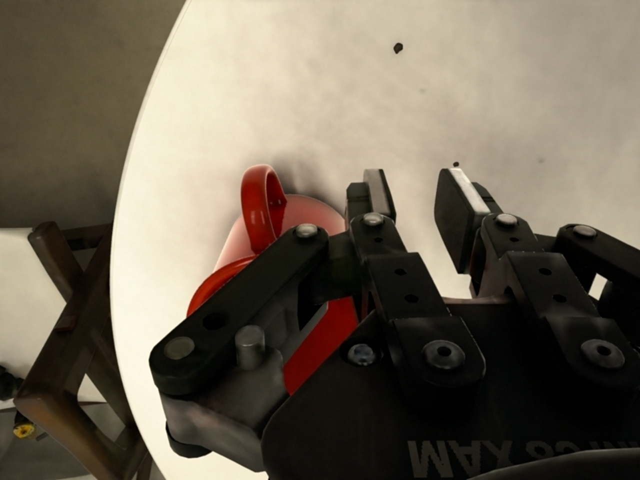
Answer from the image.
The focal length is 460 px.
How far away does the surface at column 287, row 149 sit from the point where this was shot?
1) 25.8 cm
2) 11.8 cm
1
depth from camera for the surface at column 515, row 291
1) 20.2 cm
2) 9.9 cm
2
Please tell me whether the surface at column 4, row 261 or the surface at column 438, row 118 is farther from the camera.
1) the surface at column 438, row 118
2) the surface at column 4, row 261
2
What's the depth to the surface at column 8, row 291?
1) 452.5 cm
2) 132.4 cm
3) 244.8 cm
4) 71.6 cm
4
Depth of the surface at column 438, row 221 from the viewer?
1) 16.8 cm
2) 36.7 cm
1
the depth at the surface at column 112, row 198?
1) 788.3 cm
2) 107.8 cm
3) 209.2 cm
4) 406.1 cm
2
